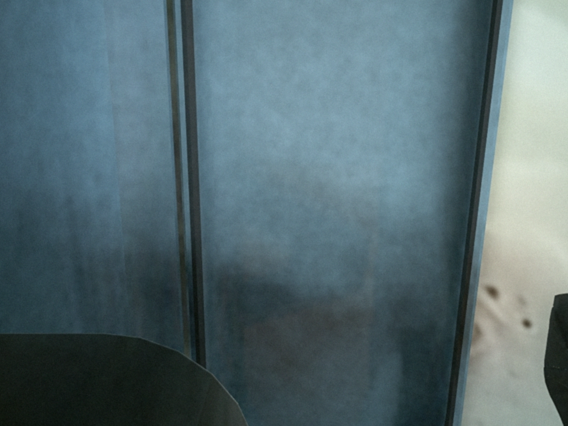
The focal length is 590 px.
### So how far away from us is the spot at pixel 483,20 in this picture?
4.4 inches

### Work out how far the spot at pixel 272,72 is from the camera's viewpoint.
4.9 inches

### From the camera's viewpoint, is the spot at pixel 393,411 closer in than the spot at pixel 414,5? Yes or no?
no

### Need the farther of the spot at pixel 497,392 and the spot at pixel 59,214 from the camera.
the spot at pixel 497,392

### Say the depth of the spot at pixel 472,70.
4.6 inches

